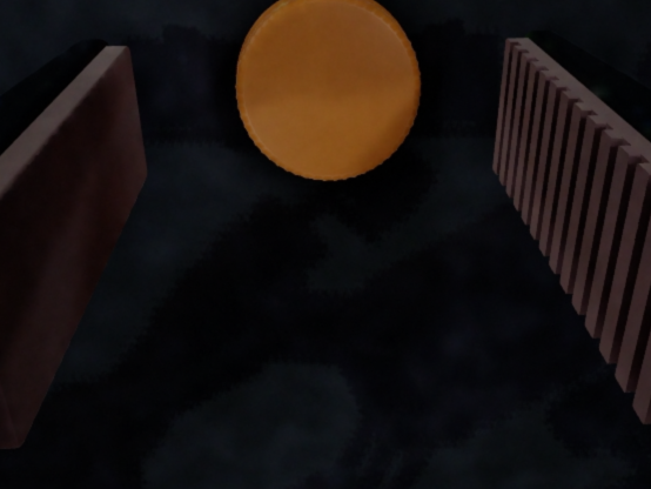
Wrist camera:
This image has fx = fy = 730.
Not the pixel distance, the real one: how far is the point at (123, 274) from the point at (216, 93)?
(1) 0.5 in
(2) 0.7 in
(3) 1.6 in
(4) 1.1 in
3
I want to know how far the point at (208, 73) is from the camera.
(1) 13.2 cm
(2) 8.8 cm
1
